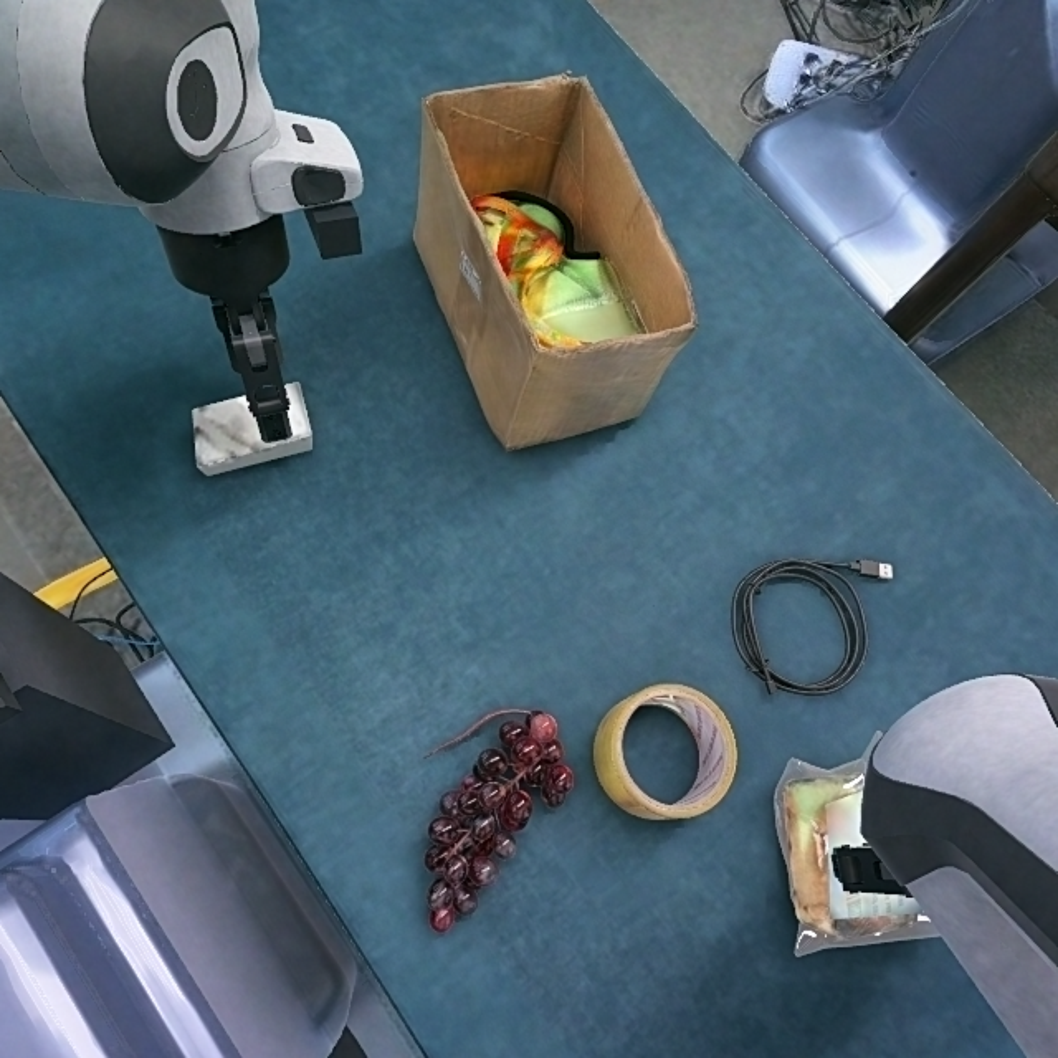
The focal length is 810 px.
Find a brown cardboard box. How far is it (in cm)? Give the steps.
Location: (486, 156)
Edges: (478, 86), (618, 423)
Size in the image = √((618 - 478)² + (423 - 86)²) = 365 px
Real size ≈ 28.1 cm
Distance from the camera = focal length × real size / size in the image = 810 × 28.1 / 365 = 62.4 cm
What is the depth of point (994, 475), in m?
0.76
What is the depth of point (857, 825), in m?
0.57
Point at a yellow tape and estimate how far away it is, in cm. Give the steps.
Location: (723, 759)
Edges: (593, 751), (735, 751)
Size in the image = 735 - 593 = 142 px
Real size ≈ 10.1 cm
Distance from the camera = focal length × real size / size in the image = 810 × 10.1 / 142 = 57.6 cm
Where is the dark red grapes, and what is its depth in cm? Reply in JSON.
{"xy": [442, 900], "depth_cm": 53.4}
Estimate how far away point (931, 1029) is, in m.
0.58
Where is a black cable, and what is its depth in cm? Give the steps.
Location: (751, 590)
Edges: (732, 627), (867, 627)
Size in the image = 867 - 732 = 135 px
Real size ≈ 11.4 cm
Distance from the camera = focal length × real size / size in the image = 810 × 11.4 / 135 = 68.4 cm
